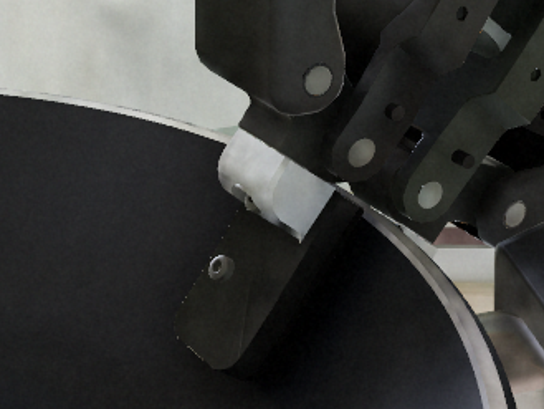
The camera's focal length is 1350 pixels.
What's the z-distance of the spot at pixel (x=219, y=272) from the camera, in centimeters? Round it. Digits only.
24
Now find how far the spot at pixel (x=462, y=15) is from the spot at pixel (x=116, y=393). Report lengths in centimeters. Round it. Digits only.
10
Can you see whether the spot at pixel (x=129, y=350) or the spot at pixel (x=429, y=10) is farther from the camera?
spot at pixel (x=129, y=350)
How much is the distance from the spot at pixel (x=429, y=10) to the spot at pixel (x=166, y=10), in centimeters? Round it. Digits only.
28
